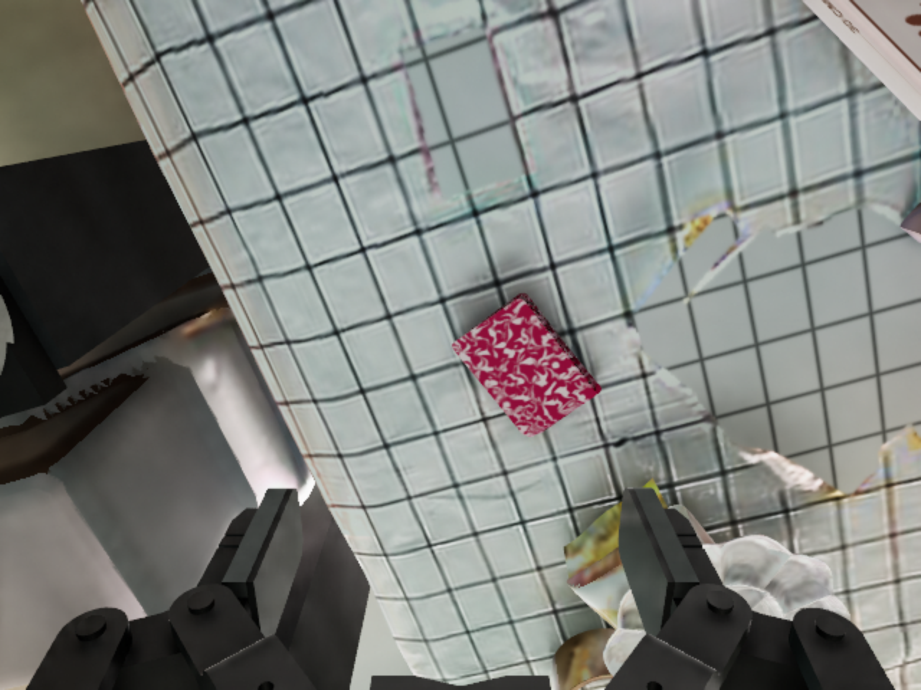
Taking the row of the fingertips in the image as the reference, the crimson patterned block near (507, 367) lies above it.
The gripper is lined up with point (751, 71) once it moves 6.7in right and 4.6in up.
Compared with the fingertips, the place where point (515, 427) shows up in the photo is higher.
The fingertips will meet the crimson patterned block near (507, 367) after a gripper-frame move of 1.2in right, 2.6in down and 9.8in forward.
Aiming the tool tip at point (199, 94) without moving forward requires 6.2in left and 4.1in up.
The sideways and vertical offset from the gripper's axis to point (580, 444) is 3.5in right and 5.4in down.
